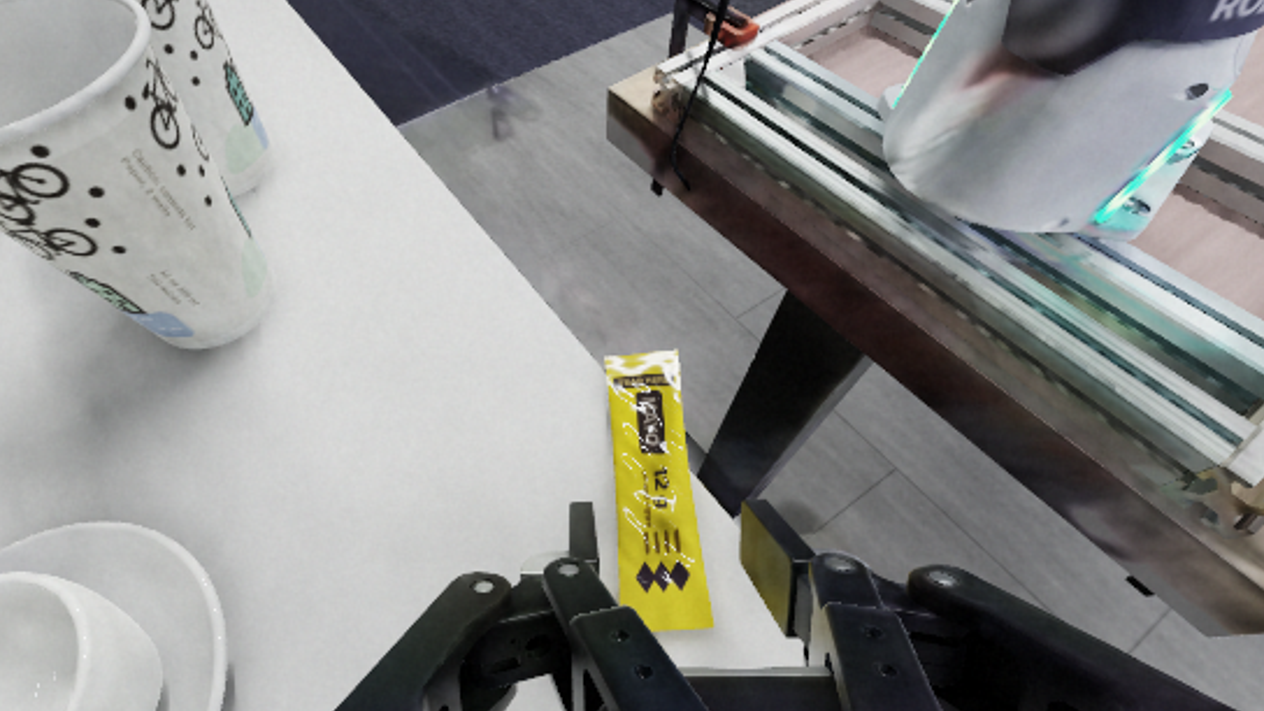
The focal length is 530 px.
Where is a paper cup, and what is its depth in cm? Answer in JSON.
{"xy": [36, 154], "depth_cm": 15.5}
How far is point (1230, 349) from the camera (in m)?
0.316
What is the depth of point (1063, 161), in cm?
30.1
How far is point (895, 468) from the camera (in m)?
1.093
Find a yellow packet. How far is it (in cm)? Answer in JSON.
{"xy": [668, 519], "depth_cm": 19.3}
